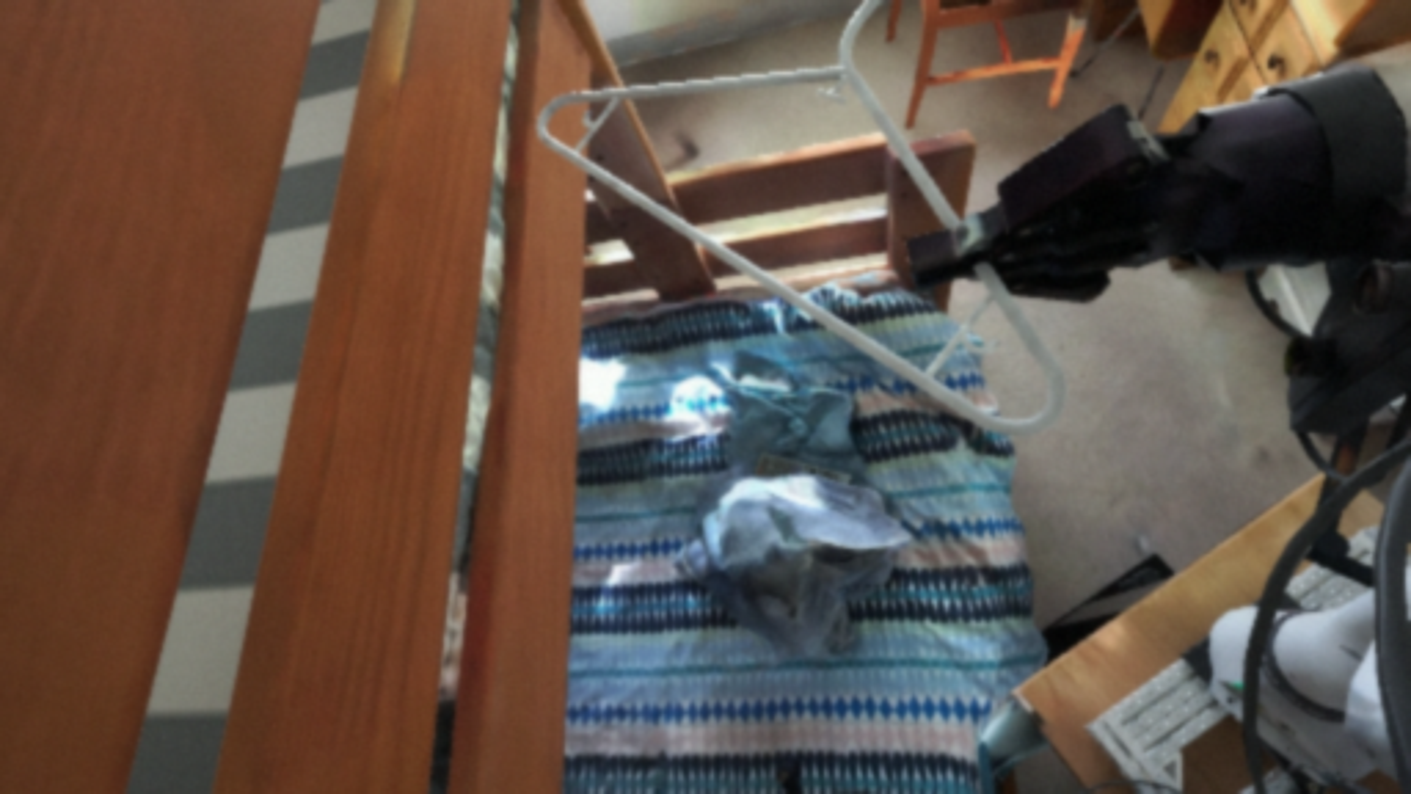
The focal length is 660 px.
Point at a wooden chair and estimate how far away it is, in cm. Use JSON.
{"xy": [943, 15], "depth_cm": 189.6}
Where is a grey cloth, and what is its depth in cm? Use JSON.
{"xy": [789, 555], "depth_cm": 110.5}
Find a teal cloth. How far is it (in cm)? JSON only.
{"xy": [797, 417], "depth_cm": 134.9}
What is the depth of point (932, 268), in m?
0.329
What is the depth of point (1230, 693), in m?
0.912
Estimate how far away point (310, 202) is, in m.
0.618
